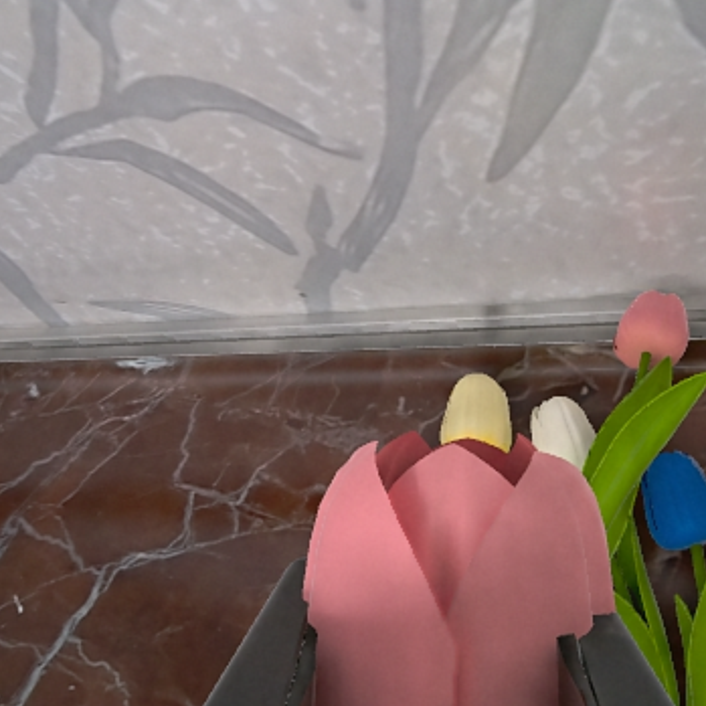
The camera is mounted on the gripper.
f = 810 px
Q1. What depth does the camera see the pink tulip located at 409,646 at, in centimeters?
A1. roughly 7.5cm

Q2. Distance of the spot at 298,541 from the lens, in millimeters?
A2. roughly 439mm

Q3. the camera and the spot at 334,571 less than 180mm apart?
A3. yes

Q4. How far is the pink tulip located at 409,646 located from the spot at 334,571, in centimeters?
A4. roughly 1.1cm

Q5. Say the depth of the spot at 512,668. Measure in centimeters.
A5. roughly 7.6cm

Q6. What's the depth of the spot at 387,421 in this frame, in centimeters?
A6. roughly 45.8cm

